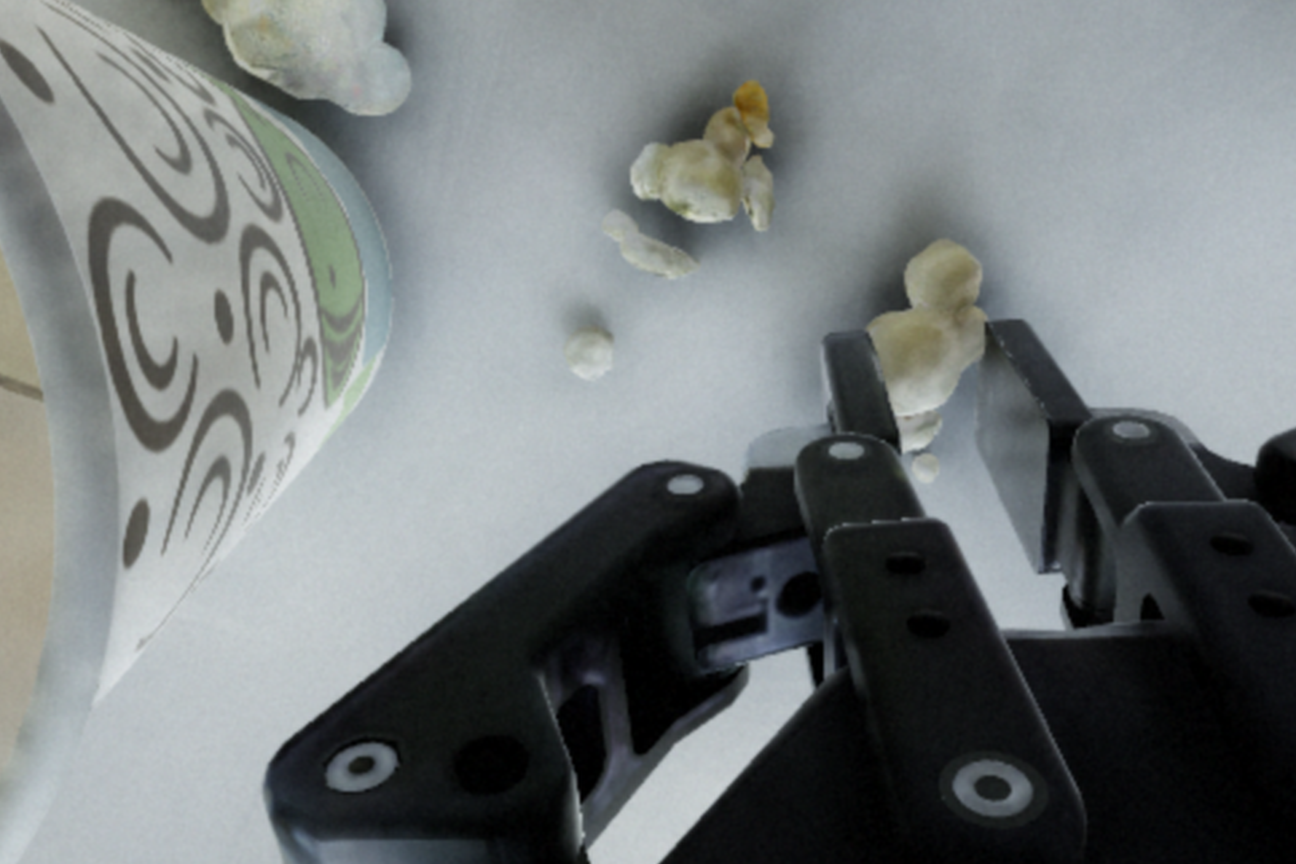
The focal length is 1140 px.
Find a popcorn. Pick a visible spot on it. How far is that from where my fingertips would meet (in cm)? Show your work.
Where the fingertips would meet: pixel (920, 388), depth ≈ 17.3 cm
Popcorn: pixel (932, 371), depth ≈ 16.3 cm
Forward = object depth − fingertip depth = 16.3 − 17.3 = -1.0 cm
Right of the fingertips ≈ 0.0 cm
Down from the fingertips ≈ -0.2 cm
Total distance = √(forward² + right² + down²) = √((-1.0)² + 0.0² + (-0.2)²) = 1.0 cm
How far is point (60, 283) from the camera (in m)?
0.062
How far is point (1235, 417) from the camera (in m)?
0.180
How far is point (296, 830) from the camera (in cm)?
8.3
